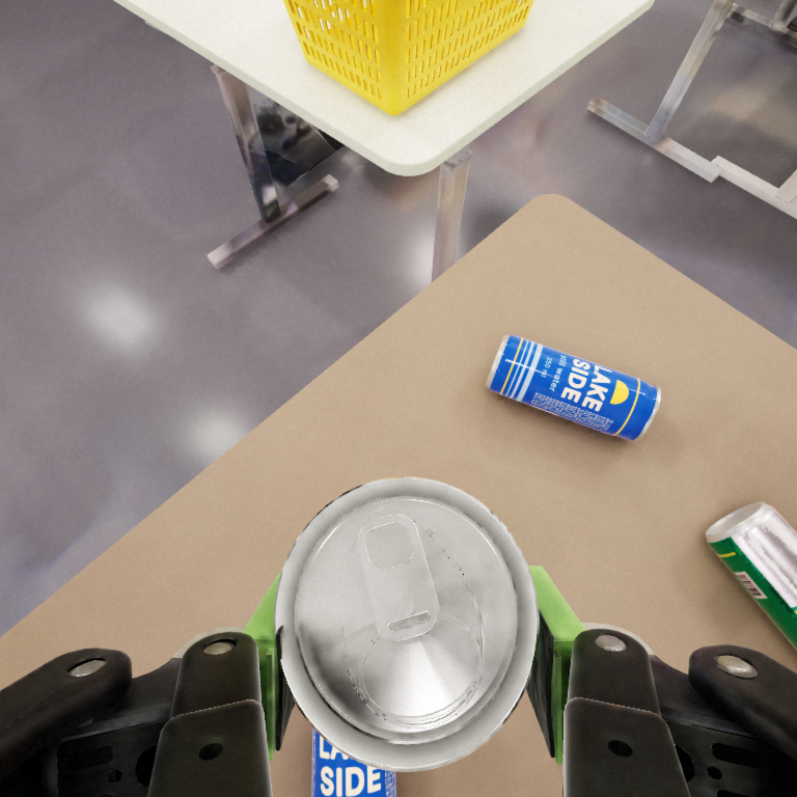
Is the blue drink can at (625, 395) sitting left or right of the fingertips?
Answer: right
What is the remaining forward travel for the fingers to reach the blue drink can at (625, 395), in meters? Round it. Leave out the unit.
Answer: 0.24
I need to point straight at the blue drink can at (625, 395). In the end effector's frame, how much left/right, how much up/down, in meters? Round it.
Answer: 0.18 to the right, 0.05 up
